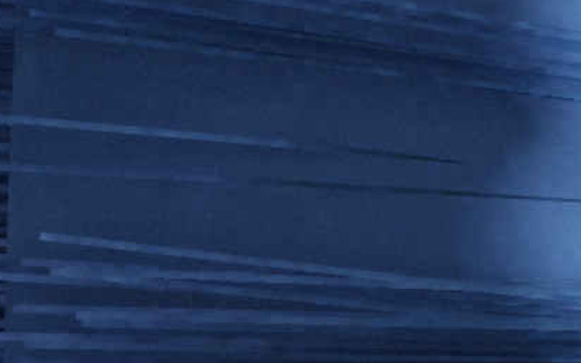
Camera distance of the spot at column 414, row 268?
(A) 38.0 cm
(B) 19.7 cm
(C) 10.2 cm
C

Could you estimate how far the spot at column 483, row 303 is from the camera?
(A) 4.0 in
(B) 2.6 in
A

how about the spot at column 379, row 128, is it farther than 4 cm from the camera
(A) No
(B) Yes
B

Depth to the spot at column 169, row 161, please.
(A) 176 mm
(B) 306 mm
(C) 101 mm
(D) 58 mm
C

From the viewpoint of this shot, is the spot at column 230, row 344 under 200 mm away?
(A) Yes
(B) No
A

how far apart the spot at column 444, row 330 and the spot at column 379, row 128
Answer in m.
0.014 m

